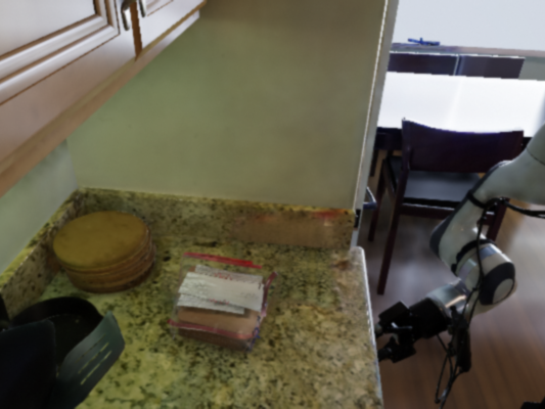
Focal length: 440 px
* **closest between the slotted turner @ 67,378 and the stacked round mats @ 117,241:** The slotted turner
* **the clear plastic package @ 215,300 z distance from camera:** 76.1 cm
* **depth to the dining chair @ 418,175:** 205.8 cm
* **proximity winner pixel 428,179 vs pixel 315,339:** Pixel 315,339
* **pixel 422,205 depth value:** 188.7 cm
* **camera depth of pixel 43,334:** 43.7 cm
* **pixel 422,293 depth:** 216.9 cm
